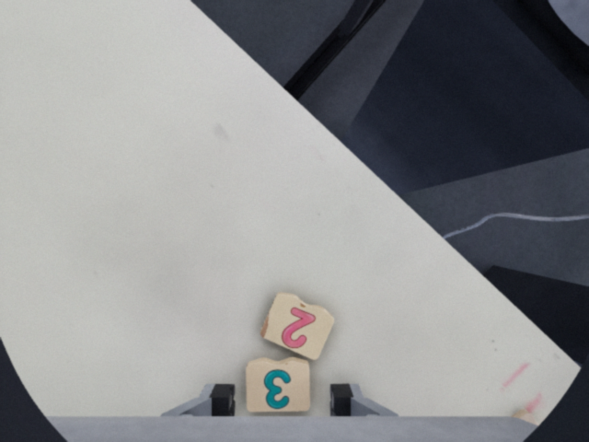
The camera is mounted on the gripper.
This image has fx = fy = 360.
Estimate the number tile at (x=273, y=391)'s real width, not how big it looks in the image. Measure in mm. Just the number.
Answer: 35
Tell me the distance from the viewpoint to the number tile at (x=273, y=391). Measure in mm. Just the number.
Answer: 199
